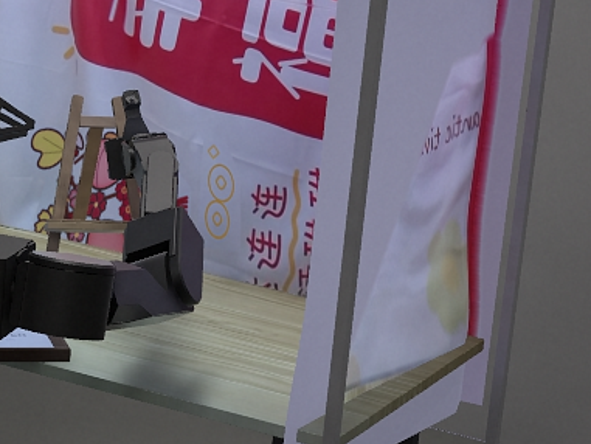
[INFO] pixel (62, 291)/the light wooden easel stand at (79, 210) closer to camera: Pixel (62, 291)
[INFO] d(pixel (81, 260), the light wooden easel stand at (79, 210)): 3ft
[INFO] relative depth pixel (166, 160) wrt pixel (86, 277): 2ft
